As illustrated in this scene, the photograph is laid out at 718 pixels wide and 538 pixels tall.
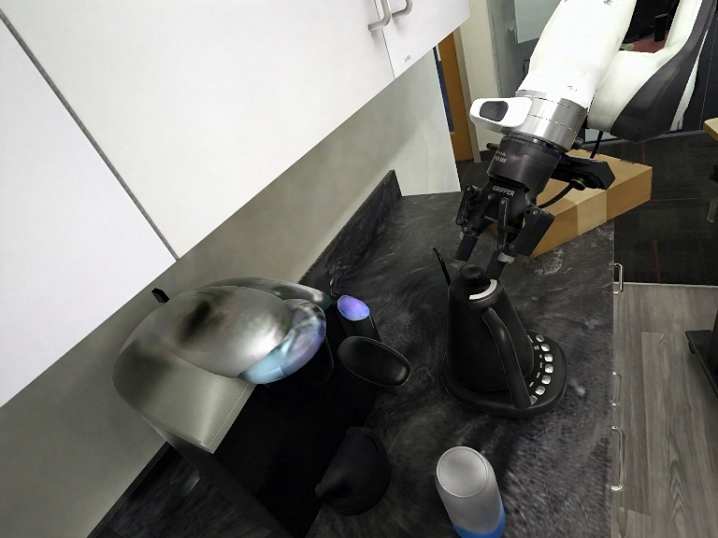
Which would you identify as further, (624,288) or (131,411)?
(624,288)

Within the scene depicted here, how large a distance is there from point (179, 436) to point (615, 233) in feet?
7.650

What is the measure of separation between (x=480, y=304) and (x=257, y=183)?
1.084ft

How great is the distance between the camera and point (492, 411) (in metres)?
0.591

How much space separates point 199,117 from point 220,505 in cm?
60.2

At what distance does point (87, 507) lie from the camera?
0.546 meters

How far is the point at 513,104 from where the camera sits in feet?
1.508

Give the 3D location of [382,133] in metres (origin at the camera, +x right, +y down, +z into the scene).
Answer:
(0.075, -0.429, 1.226)

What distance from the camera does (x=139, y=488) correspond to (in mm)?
591

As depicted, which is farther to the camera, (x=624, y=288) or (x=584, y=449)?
(x=624, y=288)

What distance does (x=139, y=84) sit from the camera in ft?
0.897

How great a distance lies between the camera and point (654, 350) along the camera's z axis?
1.508m

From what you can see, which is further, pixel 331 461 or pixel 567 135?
pixel 331 461

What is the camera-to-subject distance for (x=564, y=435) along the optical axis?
1.779ft

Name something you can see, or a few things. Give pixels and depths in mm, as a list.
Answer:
- coffee machine [222,361]: 431 mm
- black kettle [474,359]: 569 mm
- black half-disc [355,474]: 563 mm
- kettle lid [461,293]: 547 mm
- drawer [622,435]: 634 mm

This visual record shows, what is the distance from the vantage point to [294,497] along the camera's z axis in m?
0.527

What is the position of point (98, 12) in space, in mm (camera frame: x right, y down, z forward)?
(-168, -165, 250)

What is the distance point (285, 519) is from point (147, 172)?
0.469 metres
